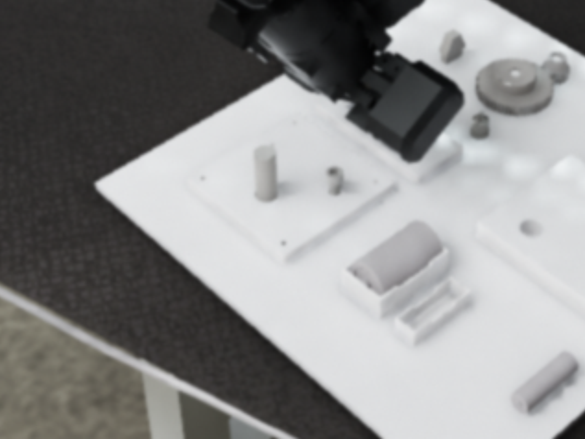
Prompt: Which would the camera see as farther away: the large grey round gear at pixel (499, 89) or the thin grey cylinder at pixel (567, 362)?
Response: large grey round gear

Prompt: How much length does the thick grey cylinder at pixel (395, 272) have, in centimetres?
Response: 6.1

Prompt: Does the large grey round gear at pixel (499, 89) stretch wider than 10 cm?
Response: no

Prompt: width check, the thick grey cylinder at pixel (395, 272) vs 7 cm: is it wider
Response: no

